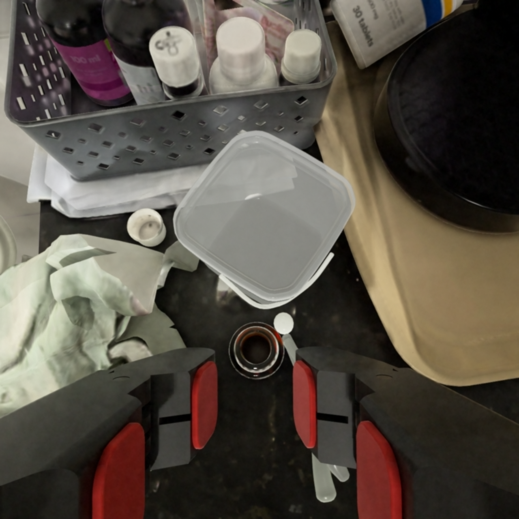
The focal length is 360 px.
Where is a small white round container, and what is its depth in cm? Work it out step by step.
Position in the image: (146, 221)
Endpoints: (133, 213), (161, 241)
Size in the image = √((161 − 133)² + (241 − 213)²) = 40 px
True size ≈ 2.8 cm
Distance from the camera = focal length × true size / size in the image = 360 × 2.8 / 40 = 25.2 cm
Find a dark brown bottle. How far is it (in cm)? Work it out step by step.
Position in the image: (166, 48)
Endpoints: (156, 69), (198, 58)
Size in the image = √((198 − 156)² + (69 − 58)²) = 43 px
True size ≈ 2.4 cm
Distance from the camera = focal length × true size / size in the image = 360 × 2.4 / 43 = 20.1 cm
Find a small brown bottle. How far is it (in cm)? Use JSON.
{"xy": [261, 357], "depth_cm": 24.2}
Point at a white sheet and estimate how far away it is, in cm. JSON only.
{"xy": [185, 176], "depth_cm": 27.5}
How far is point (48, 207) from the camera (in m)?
0.278
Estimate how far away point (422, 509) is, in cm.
7.7
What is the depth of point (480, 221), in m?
0.250
